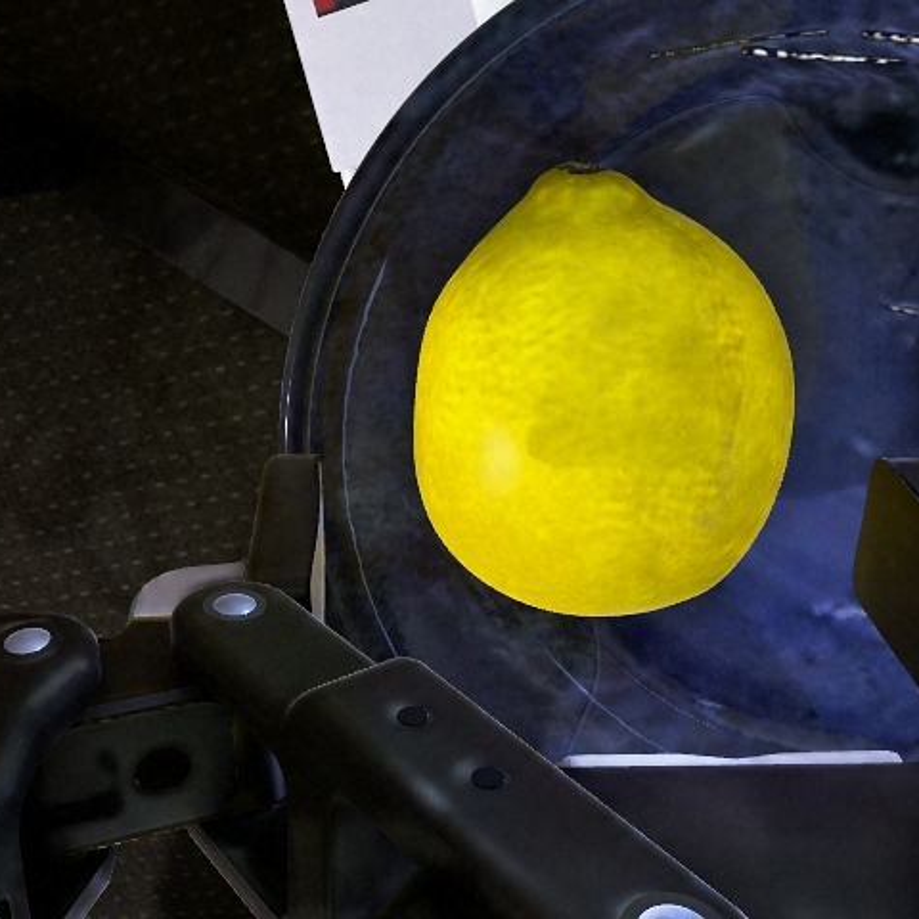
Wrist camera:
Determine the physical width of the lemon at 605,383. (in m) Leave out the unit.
0.064

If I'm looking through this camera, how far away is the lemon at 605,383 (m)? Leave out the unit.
0.180

